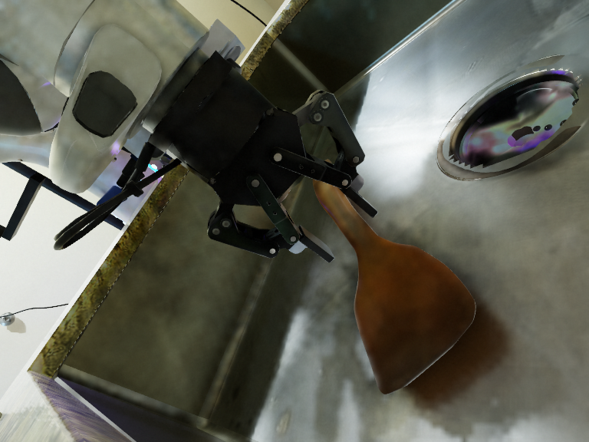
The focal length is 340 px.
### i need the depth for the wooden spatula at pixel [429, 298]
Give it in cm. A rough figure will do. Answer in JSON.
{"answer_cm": 20}

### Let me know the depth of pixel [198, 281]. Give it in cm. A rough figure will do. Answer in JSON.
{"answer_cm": 36}

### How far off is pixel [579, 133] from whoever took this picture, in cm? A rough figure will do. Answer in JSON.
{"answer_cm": 21}

